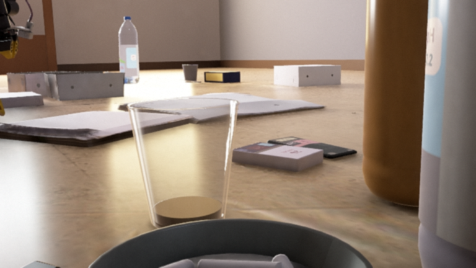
Prompt: Jaw opening for the white box located at column 287, row 77?
1. 8.1 cm
2. 20.8 cm
3. 33.2 cm
4. 13.0 cm
Response: 1. 8.1 cm

Prompt: At what distance from the camera does the clear water bottle located at column 126, row 41 appear?
1. 129.0 cm
2. 218.6 cm
3. 45.0 cm
4. 76.2 cm
Response: 2. 218.6 cm

Prompt: How far away from the viewer does the white box located at column 287, row 77 sit?
1. 131.6 cm
2. 187.2 cm
Response: 2. 187.2 cm

Prompt: Length of the white box located at column 287, row 77?
1. 43.0 cm
2. 66.6 cm
3. 27.8 cm
4. 18.0 cm
Response: 3. 27.8 cm

Prompt: depth check: the clear tumbler located at column 186, row 147 vs the small flat box located at column 296, row 160, which is farther
1. the clear tumbler
2. the small flat box
Response: 2. the small flat box

